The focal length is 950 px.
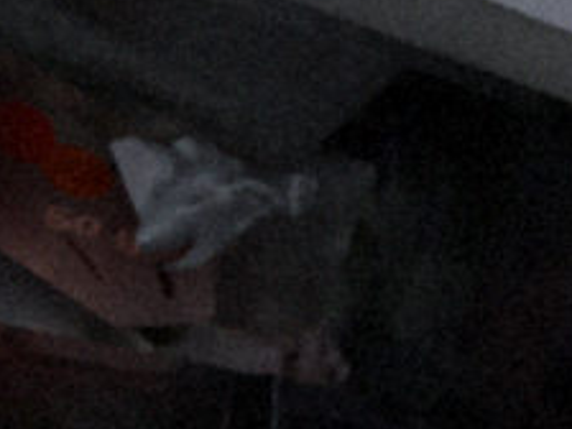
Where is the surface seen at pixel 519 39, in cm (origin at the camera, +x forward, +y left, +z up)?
(25.8, -6.4, 4.8)

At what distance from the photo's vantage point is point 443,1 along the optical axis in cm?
24.8

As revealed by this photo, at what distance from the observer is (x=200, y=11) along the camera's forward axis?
1.527 ft

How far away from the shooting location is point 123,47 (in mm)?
491

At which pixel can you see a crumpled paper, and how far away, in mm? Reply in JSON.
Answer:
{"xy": [167, 180], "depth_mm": 374}

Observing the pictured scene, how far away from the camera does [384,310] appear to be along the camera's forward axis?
624 millimetres

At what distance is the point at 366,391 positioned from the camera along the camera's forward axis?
61.8 centimetres

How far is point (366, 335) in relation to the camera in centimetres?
63.7

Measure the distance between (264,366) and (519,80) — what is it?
441mm

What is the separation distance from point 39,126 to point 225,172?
86 millimetres

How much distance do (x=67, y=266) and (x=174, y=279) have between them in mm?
48

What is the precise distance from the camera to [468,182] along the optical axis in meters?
0.571

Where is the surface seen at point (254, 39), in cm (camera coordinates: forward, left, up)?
(47.4, 1.6, 8.8)

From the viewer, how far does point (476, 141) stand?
0.573 meters
